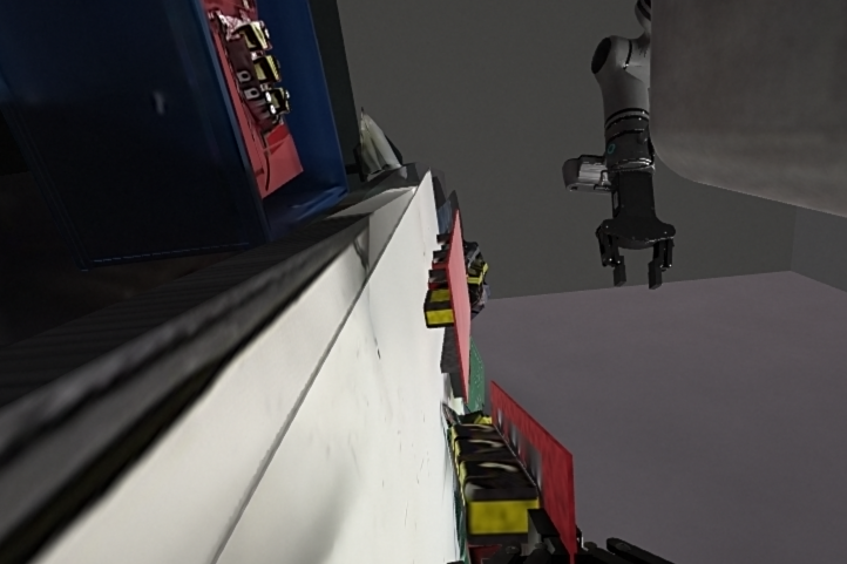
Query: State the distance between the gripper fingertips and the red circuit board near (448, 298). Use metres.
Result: 0.233 metres, roughly.
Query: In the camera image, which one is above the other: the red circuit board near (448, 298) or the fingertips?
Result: In the camera image, the red circuit board near (448, 298) is above the fingertips.
